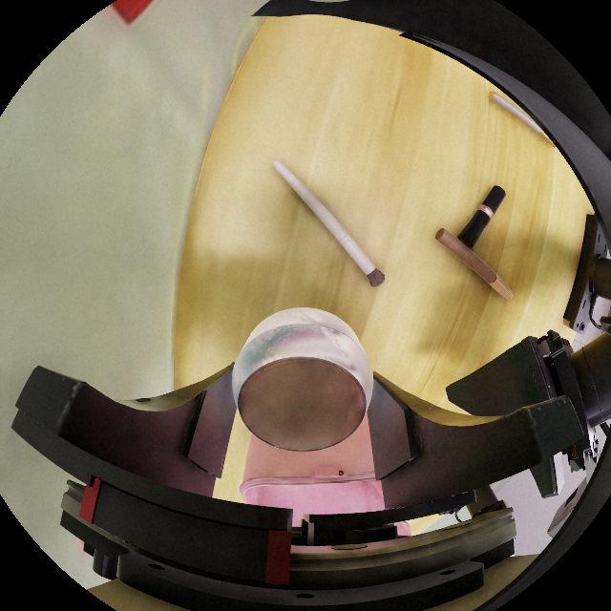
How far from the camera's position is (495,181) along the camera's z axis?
18.8 centimetres

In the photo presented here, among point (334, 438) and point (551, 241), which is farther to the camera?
point (551, 241)

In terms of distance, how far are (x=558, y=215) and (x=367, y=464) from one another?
0.392 m

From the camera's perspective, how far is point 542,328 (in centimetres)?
24.3

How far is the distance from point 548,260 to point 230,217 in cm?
39.2

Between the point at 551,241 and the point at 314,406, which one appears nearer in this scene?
the point at 314,406

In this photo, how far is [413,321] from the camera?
0.766 ft

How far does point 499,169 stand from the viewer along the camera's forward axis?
0.183 meters

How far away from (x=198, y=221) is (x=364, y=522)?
0.772 ft

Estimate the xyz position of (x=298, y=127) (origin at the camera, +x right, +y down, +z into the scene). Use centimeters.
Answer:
(-0.6, -15.6, 17.8)

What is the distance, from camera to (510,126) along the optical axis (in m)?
0.164

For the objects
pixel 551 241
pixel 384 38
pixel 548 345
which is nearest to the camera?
pixel 548 345

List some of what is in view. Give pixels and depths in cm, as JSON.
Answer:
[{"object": "makeup brush", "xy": [328, 221], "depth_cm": 19.4}, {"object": "black lipstick", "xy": [467, 232], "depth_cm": 19.2}, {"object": "slender cosmetic tube", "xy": [489, 278], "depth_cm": 20.7}]

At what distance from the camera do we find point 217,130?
17.6cm

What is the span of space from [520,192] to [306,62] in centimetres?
27.1

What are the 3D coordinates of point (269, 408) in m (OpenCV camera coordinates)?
(-0.016, 0.047, 0.106)

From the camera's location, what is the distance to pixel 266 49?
147mm

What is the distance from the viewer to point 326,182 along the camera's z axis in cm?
19.4
